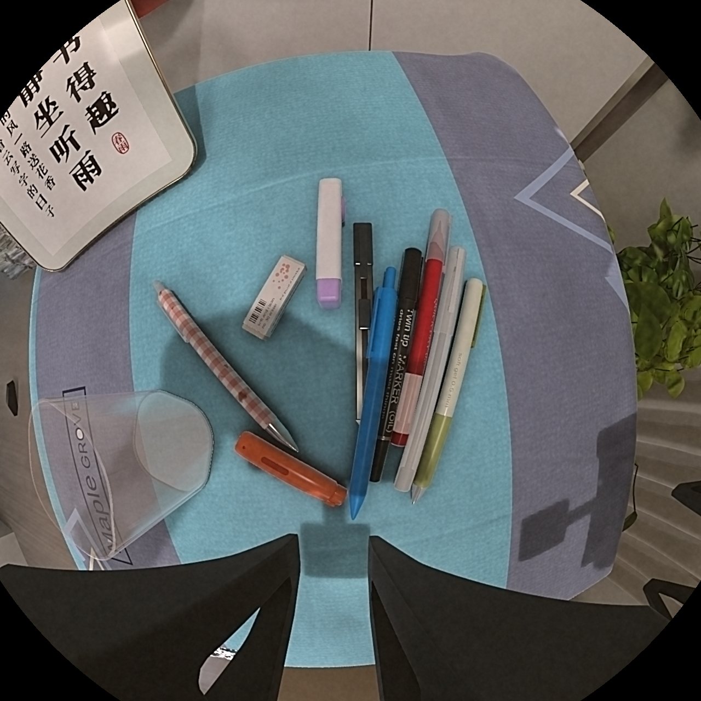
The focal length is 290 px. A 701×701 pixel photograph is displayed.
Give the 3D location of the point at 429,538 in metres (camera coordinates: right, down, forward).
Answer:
(0.053, 0.127, 0.161)

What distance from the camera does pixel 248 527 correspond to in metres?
0.162

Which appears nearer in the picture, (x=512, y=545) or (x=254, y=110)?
(x=512, y=545)

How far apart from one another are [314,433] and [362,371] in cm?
4.8

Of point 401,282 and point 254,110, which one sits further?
point 254,110

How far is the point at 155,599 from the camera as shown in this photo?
0.059 feet

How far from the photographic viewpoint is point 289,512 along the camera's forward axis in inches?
6.42

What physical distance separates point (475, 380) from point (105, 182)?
314 mm

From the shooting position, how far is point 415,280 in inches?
6.37

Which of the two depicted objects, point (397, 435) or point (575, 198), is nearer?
point (397, 435)

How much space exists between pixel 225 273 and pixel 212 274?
0.034 feet

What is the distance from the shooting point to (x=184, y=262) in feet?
0.572

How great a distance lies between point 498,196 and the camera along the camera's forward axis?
0.178 m

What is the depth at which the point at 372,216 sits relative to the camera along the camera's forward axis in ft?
0.578

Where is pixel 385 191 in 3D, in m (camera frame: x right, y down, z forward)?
(0.024, -0.109, 0.177)

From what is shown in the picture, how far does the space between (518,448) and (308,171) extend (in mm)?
243

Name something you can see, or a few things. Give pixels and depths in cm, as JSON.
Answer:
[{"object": "blue pen", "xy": [370, 409], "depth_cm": 15.2}, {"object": "red gel pen", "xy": [434, 282], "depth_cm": 16.1}, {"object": "clear plastic pen cup", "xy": [119, 469], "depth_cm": 7.9}, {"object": "pink checkered pen", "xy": [227, 375], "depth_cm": 15.8}, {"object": "white pen", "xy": [438, 365], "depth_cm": 15.8}]

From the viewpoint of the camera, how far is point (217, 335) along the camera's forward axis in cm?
17.1
